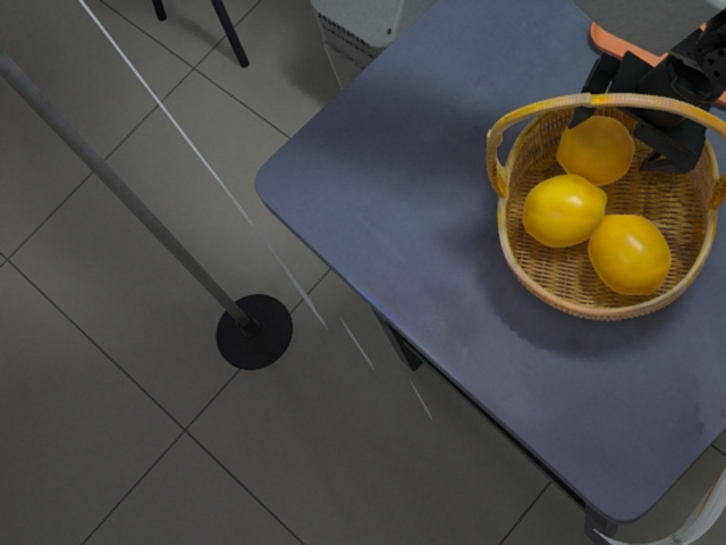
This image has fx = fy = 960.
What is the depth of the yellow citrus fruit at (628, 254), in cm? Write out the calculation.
Physical size ~ 8.1 cm
Edge pixels: (589, 254), (670, 254)
Apparent size = 670 - 589 = 81 px
Distance = focal length * physical size / apparent size = 960 * 8.1 / 81 = 96.0 cm
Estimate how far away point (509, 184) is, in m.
1.08
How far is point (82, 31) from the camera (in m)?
2.34
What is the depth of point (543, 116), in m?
1.05
